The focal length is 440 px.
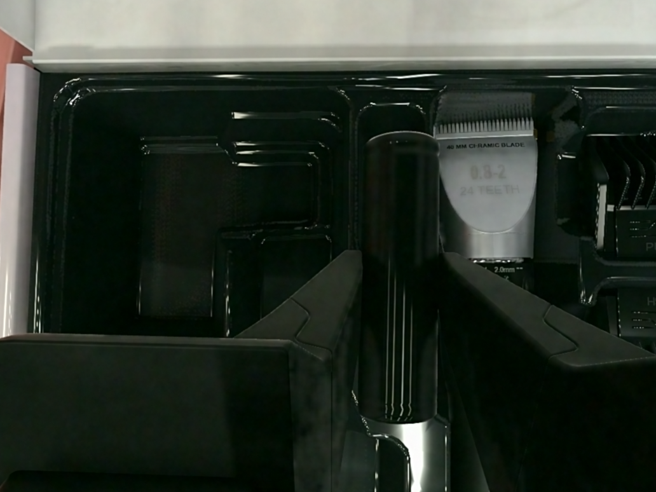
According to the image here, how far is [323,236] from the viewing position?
0.19 metres

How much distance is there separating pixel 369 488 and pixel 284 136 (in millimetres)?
144

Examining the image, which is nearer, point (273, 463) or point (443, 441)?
point (273, 463)

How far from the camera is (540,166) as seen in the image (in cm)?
17.3

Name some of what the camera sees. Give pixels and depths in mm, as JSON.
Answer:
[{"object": "black cylinder", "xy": [398, 171], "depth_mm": 100}, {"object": "black guide comb", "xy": [634, 227], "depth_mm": 154}]

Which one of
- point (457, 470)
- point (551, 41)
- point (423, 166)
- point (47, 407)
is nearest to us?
point (47, 407)

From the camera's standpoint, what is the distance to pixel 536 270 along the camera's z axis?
0.571ft

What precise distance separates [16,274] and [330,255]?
0.11 m

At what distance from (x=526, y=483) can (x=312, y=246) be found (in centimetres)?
13.6

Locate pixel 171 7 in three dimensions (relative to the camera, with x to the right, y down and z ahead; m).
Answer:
(-0.053, -0.082, 0.149)

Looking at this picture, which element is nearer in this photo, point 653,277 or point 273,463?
point 273,463

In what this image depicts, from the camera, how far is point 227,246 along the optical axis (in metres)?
0.17

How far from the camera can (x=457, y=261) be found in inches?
3.84

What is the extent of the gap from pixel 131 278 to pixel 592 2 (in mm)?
203

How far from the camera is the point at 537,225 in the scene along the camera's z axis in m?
0.17

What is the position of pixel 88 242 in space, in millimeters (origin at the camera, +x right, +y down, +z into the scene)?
(-91, -2, 170)

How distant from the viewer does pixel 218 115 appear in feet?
0.58

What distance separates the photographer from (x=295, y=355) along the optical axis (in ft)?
0.12
